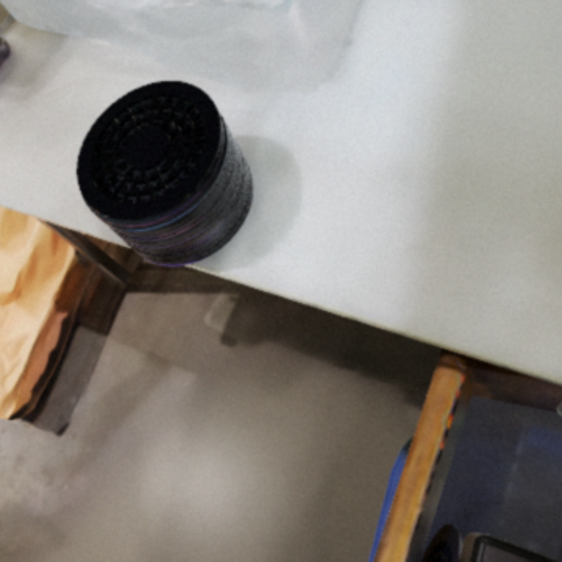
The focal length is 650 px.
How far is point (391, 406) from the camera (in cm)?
74.1
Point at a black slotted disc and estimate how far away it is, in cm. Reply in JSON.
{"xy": [145, 158], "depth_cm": 39.8}
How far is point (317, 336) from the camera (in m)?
0.807
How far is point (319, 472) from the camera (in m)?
0.743
